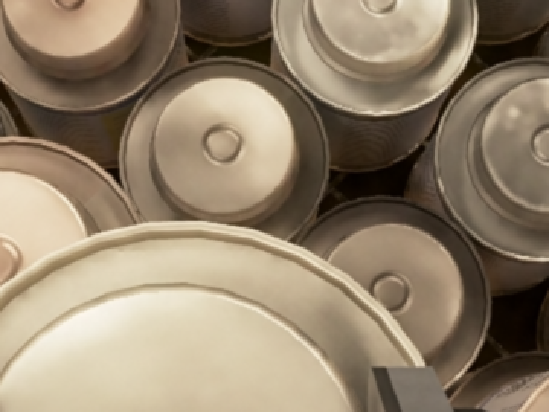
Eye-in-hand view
Prompt: So how far is the spot at (334, 197) from the basket can at pixel (372, 17)?
1) 10.7 cm 2) 5.4 cm
Response: 1

Prompt: Depth-wise, the spot at (272, 241) or the basket can at pixel (372, 17): which comes first?
1) the spot at (272, 241) 2) the basket can at pixel (372, 17)
Response: 1

Prompt: Work out which of the spot at (275, 3) and the spot at (334, 197) is closer to the camera.
1) the spot at (275, 3) 2) the spot at (334, 197)
Response: 1

Prompt: Find the depth of the spot at (223, 171).
1) 100.9 cm 2) 62.6 cm 3) 38.8 cm
Response: 3

